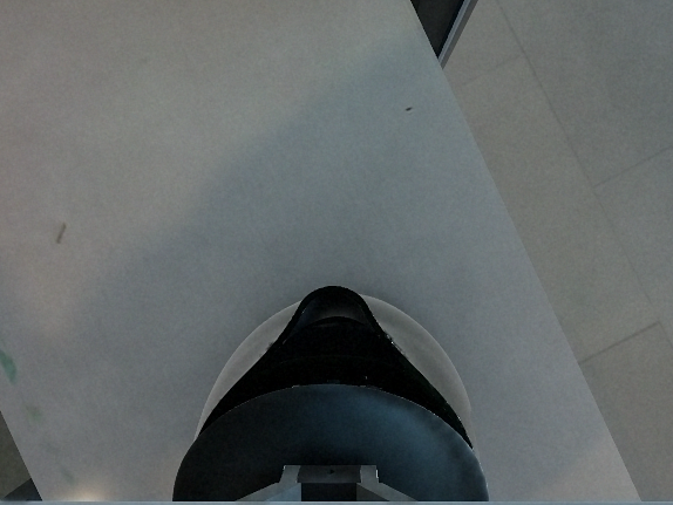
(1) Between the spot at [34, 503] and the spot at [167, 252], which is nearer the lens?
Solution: the spot at [34, 503]
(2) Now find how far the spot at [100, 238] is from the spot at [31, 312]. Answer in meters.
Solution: approximately 0.075 m
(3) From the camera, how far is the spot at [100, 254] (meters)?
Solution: approximately 0.439 m
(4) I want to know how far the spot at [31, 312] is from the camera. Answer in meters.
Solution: approximately 0.440 m
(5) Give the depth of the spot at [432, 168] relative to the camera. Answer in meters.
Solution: approximately 0.432 m
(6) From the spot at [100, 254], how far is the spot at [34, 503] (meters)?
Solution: approximately 0.323 m
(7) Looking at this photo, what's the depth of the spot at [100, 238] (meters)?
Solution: approximately 0.439 m
